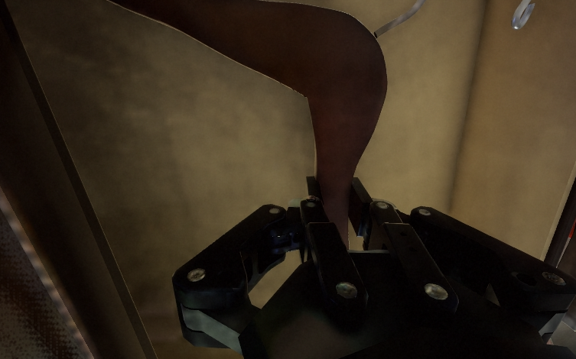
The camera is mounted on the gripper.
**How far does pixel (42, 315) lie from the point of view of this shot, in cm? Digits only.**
6.5

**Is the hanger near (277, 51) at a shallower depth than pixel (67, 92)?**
yes

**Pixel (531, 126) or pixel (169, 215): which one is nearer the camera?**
pixel (531, 126)

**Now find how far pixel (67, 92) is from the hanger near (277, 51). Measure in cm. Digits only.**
13.7

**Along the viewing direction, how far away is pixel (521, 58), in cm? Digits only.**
16.2

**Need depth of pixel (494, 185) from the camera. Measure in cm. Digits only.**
19.2

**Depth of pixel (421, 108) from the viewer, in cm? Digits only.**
20.3

